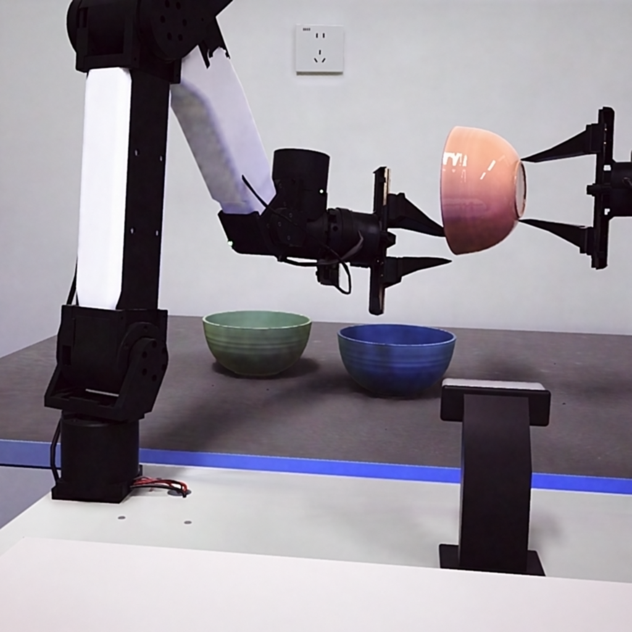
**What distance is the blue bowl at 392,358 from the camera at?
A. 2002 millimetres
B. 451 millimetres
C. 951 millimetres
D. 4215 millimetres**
C.

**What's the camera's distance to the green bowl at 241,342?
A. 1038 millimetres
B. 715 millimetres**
A.

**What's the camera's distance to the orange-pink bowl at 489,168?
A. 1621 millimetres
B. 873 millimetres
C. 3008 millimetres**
B.

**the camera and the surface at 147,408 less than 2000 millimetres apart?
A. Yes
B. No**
A.

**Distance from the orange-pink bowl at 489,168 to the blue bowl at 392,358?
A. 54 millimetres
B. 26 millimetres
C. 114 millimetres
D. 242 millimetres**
D.

